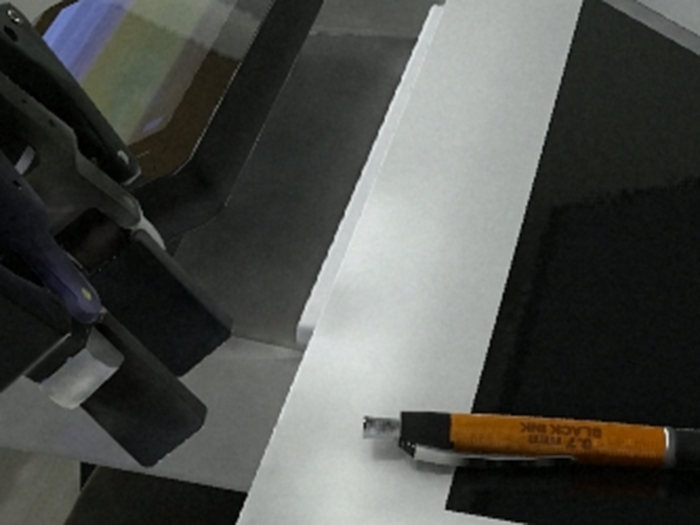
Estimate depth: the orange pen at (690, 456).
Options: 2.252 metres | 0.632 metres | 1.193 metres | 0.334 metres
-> 0.632 metres
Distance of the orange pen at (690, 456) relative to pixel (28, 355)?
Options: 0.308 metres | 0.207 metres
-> 0.207 metres
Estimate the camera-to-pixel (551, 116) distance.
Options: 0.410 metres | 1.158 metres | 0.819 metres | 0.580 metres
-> 0.819 metres
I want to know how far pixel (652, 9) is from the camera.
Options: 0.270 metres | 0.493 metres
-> 0.493 metres
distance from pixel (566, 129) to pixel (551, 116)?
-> 0.010 metres
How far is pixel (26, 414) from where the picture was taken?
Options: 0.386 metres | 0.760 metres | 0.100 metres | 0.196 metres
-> 0.760 metres
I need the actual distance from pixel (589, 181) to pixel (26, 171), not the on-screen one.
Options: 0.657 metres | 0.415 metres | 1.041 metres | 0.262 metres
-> 0.262 metres
